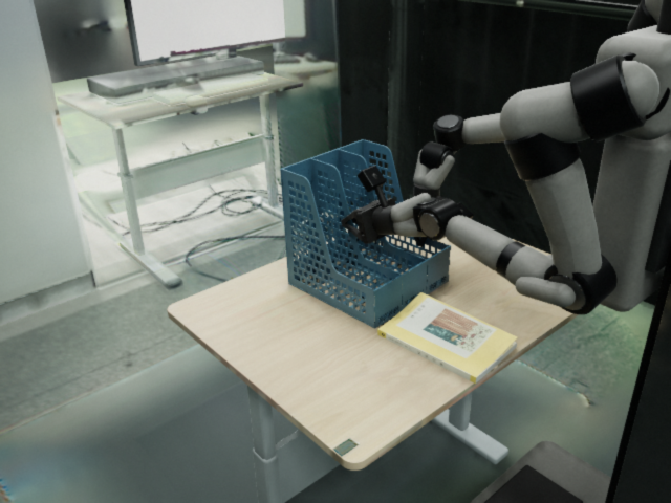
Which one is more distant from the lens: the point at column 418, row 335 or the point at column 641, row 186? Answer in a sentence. The point at column 418, row 335 lies farther out.
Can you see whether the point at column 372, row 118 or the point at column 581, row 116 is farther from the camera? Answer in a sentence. The point at column 372, row 118 is the farther one.
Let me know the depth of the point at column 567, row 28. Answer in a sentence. I'd say 237 centimeters.
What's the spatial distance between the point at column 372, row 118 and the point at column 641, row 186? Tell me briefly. Roughly 229 centimeters in a straight line.
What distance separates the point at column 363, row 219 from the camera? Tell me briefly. Roughly 124 centimeters from the viewpoint.
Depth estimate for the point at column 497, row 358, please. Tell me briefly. About 116 centimeters from the camera.
